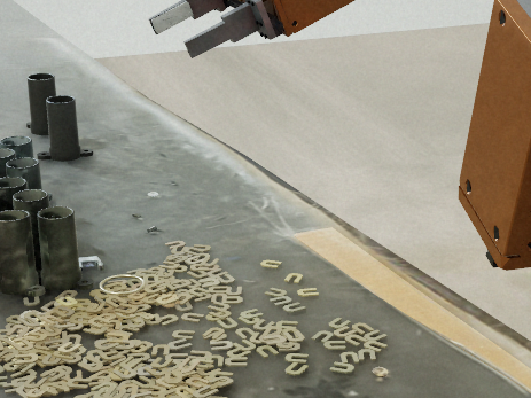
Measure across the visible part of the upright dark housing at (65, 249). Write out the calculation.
Physical size ≈ 4.9 cm
Opposite edges: (65, 206), (65, 289)
Size in pixels = 289 - 206 = 83 px
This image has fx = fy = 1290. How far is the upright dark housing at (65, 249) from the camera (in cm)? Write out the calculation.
Depth = focal length × physical size / size in pixels = 1290 × 4.9 / 83 = 76.2 cm
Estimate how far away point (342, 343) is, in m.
0.70
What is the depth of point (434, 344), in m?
0.70
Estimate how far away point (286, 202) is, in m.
0.90
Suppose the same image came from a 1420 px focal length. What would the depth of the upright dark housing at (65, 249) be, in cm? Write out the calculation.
Depth = focal length × physical size / size in pixels = 1420 × 4.9 / 83 = 83.8 cm
